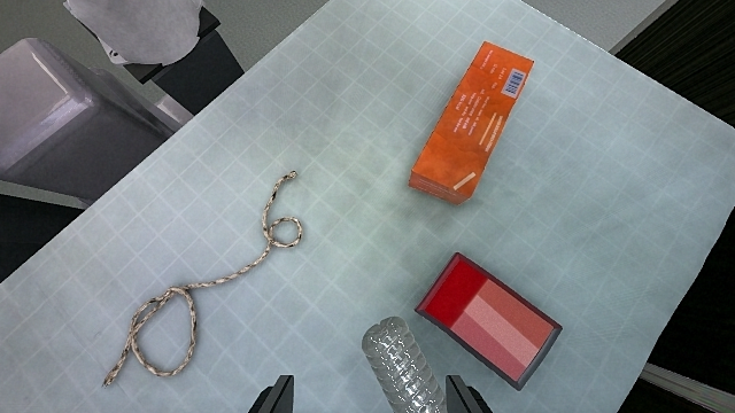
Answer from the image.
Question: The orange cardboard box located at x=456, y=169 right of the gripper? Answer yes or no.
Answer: Yes

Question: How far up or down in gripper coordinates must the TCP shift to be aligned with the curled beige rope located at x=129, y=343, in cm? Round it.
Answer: 6 down

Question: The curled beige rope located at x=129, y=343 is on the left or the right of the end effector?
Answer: left

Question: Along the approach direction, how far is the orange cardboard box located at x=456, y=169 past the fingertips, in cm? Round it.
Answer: 16

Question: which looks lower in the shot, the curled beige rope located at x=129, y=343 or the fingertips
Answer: The fingertips

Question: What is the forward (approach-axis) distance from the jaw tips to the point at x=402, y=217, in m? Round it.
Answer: 0.21

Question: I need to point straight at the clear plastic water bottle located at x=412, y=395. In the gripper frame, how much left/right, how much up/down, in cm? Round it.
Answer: 5 right, 8 down

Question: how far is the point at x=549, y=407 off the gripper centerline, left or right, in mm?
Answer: 222 right

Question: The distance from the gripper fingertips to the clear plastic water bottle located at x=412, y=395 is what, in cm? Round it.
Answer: 15

